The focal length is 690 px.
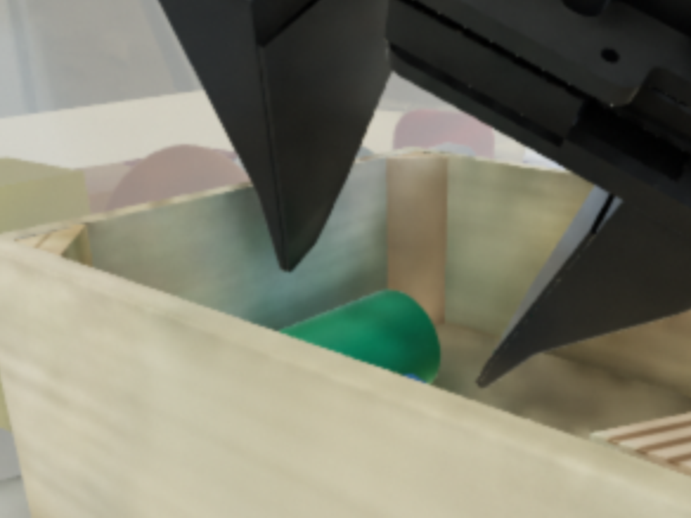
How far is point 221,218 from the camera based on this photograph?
6.68 inches

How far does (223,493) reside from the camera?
0.344ft

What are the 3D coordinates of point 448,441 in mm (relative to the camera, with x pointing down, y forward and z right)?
(20, 73, 11)

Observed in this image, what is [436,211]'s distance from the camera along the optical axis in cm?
21.8

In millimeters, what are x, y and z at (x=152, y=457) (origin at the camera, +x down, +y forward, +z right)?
(31, 116, -29)

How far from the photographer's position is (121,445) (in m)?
0.121

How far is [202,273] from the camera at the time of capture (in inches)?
6.65

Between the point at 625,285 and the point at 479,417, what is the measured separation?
0.043 m

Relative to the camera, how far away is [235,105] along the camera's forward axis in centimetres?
12.9

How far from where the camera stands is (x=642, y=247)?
0.093 m

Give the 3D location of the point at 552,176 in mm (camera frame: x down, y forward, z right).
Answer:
(-24, 190, 60)

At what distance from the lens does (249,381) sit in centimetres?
9.3

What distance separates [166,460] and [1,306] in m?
0.046

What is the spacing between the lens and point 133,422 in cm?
11.6
